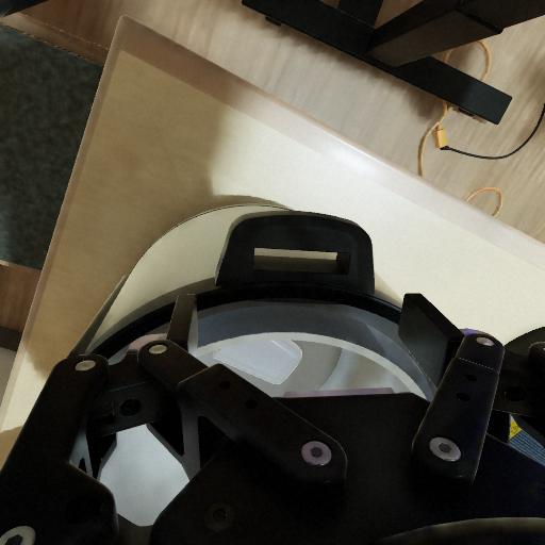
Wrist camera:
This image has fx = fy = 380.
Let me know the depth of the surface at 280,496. 2.8 in
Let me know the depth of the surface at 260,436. 2.9 in
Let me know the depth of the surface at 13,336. 46.6 in
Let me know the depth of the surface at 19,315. 47.1 in
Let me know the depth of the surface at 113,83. 13.6 in
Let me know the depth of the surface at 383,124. 43.1 in
